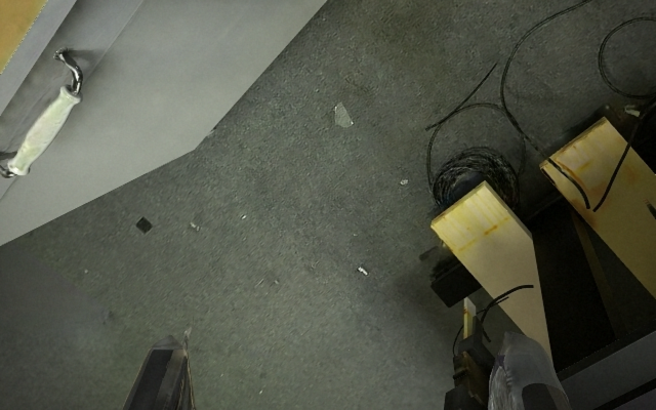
Q: Need depth of the surface at (606, 181) from the camera. I need it in centimeters. Leave out the unit.
A: 105.0
Q: Need depth of the surface at (178, 104) from the camera. I need it in centimeters. Leave out the unit.
A: 87.6
Q: Need depth of the surface at (552, 170) from the camera. I need it in centimeters. Leave out the unit.
A: 106.7
Q: Need depth of the surface at (108, 150) from the camera. I need it in centimeters. Leave out the unit.
A: 78.9
Q: Need depth of the surface at (303, 22) from the camera. I need it in centimeters. Leave out the unit.
A: 108.4
Q: Need depth of the surface at (602, 162) from the camera. I need it in centimeters. Leave out the unit.
A: 104.1
